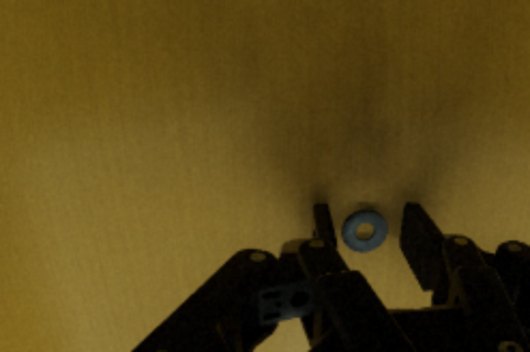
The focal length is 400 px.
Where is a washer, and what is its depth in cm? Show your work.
Position in the image: (378, 224)
Edge pixels: (348, 246), (380, 214)
Size in pixels = √((380 - 348)² + (246 - 214)²) = 45 px
Actual size ≈ 2.0 cm
Depth = focal length × actual size / size in pixels = 400 × 2.0 / 45 = 17.8 cm
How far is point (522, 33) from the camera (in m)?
0.141
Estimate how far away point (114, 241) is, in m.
0.172
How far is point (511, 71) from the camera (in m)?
0.147
